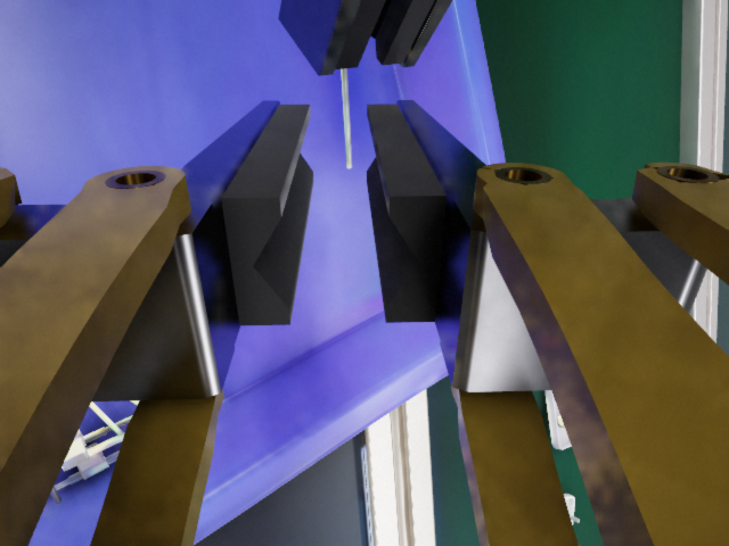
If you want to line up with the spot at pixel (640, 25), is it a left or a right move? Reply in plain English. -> Compared with the jaws, the spot at pixel (640, 25) is off to the right.
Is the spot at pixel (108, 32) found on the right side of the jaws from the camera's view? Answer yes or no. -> no
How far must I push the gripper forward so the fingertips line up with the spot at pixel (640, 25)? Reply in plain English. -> Along where the gripper points, the separation between its tips and the spot at pixel (640, 25) is 26.1 centimeters.
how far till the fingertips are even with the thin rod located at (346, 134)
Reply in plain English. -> Depth-wise, along the approach, the thin rod located at (346, 134) lies in front of the fingers by 1.4 centimeters.
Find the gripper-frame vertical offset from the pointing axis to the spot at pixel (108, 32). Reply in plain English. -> The gripper's vertical error to the spot at pixel (108, 32), expressed in its own frame, is 2.4 centimeters up.
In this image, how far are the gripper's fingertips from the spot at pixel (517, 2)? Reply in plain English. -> The gap between the jaw tips and the spot at pixel (517, 2) is about 22.1 centimeters.
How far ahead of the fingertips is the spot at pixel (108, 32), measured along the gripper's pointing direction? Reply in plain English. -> Counting only the direction the gripper points, the spot at pixel (108, 32) is ahead of the jaw tips by 5.1 centimeters.
